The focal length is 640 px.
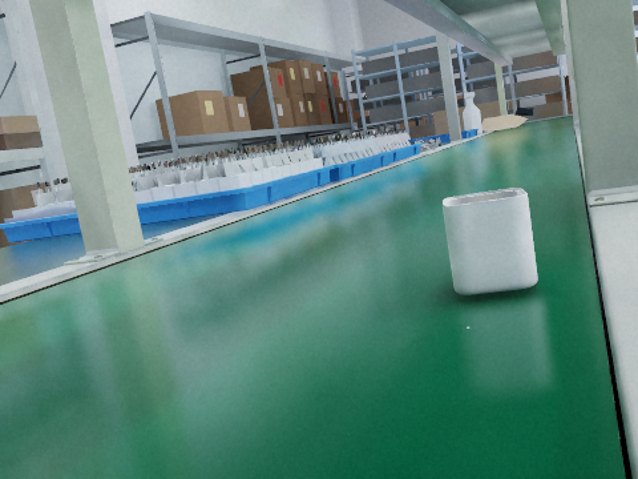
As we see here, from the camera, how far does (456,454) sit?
0.147 m

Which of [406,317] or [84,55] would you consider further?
[84,55]

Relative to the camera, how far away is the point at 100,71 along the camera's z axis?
0.603 metres

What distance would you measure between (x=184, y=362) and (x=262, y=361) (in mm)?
36

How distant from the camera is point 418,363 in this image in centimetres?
20.8

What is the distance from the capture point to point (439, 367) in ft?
0.661

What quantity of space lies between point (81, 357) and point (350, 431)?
167mm

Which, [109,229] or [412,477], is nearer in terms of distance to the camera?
[412,477]

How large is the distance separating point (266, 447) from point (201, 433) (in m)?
0.026

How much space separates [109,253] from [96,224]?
0.100 feet

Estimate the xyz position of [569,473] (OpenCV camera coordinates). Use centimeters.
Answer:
(5.2, 4.8, 13.1)

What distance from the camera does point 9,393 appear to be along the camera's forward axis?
0.255 meters

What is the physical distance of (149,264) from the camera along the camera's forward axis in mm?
556

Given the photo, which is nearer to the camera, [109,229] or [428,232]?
[428,232]

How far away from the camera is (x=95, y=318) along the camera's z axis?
0.369 m

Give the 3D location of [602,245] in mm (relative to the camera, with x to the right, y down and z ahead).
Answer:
(134, 3, 299)

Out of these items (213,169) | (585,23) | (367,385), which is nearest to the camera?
(367,385)

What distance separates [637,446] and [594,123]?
35.2 cm

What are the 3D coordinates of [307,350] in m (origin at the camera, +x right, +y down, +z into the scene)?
(-0.004, 0.042, 0.242)

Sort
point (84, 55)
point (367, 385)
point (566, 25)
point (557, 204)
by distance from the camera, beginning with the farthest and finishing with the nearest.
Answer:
point (566, 25), point (84, 55), point (557, 204), point (367, 385)

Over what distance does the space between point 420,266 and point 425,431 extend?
0.657 feet

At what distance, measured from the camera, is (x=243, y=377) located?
22.5cm

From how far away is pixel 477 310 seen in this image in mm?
255
